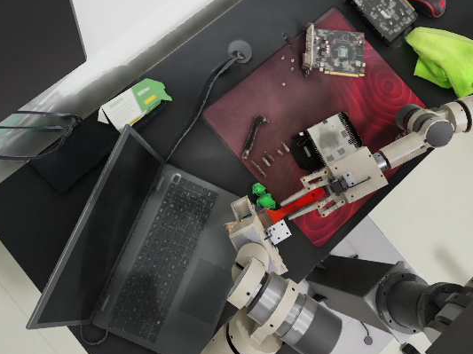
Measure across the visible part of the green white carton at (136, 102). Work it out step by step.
Actual size ≈ 15.3 cm
Edges: (105, 123), (164, 85)
Apparent size = √((164 - 105)² + (123 - 85)²) = 70 px
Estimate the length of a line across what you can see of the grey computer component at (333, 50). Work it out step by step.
Actual size ≈ 11.1 cm
Edges: (333, 30), (333, 74)
Apparent size = 74 - 30 = 44 px
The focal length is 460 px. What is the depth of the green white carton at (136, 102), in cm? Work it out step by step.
Distance from the camera = focal length · actual size / apparent size = 460 · 15.3 / 70 = 100.5 cm
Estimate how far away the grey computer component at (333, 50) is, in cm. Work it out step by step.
Distance from the camera = focal length · actual size / apparent size = 460 · 11.1 / 44 = 116.0 cm
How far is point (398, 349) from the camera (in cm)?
174.6
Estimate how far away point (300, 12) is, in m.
1.12
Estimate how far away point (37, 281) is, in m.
0.93
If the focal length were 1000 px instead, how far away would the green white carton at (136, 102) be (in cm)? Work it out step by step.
Distance from the camera = focal length · actual size / apparent size = 1000 · 15.3 / 70 = 218.6 cm
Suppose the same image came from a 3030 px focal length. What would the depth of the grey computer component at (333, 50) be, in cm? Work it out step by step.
Distance from the camera = focal length · actual size / apparent size = 3030 · 11.1 / 44 = 764.4 cm
